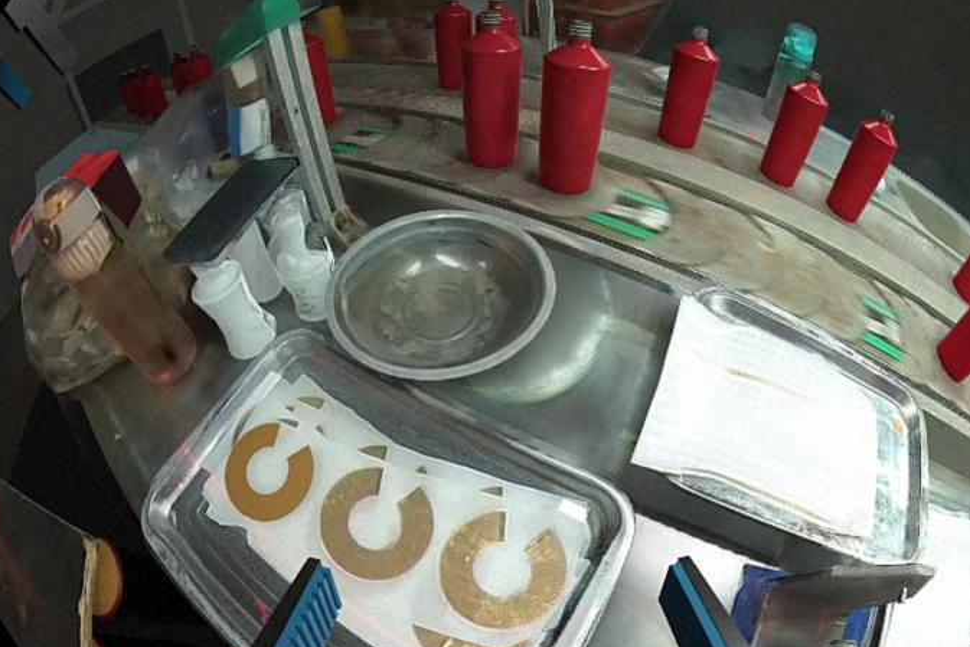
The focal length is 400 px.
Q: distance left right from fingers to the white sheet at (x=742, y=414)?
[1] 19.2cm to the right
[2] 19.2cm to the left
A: [1]
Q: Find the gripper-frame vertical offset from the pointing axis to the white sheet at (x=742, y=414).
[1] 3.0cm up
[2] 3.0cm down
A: [2]
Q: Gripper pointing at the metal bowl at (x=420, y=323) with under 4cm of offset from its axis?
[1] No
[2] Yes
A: [1]
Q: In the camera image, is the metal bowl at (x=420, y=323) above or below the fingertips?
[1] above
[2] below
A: [1]
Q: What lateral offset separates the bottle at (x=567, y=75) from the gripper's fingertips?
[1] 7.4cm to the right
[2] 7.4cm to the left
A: [1]
